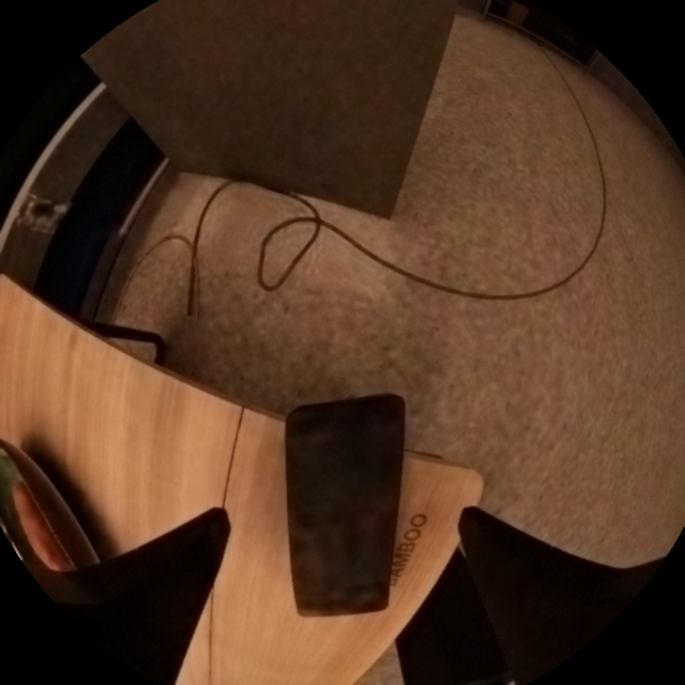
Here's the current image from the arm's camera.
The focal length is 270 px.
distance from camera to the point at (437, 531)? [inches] Roughly 4.8 inches
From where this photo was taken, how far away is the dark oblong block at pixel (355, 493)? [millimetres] Roughly 99 millimetres
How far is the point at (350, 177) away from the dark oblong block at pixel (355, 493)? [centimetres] Roughly 43.8 centimetres
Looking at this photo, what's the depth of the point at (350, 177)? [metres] Roughly 0.382 metres
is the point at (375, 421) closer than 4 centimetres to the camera No
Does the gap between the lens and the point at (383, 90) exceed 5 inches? Yes
